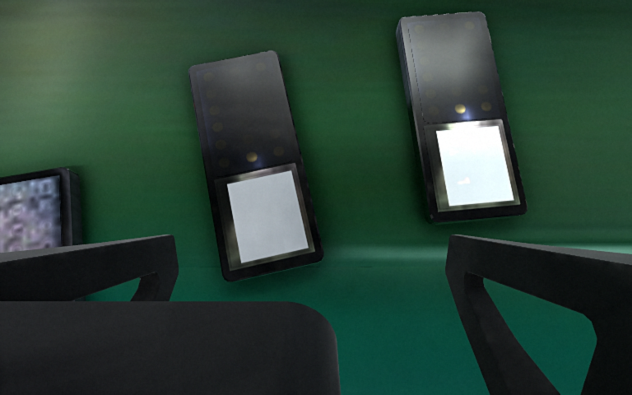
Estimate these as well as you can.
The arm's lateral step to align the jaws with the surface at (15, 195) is 15.7 cm left.
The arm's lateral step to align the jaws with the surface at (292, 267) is 1.1 cm left.
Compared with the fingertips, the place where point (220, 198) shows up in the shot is higher.
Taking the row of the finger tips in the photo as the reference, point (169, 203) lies above it.
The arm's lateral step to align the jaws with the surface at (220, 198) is 4.9 cm left.
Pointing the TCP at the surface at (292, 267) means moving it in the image down.
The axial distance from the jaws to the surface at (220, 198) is 7.4 cm.
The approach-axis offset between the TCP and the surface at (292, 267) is 5.6 cm.
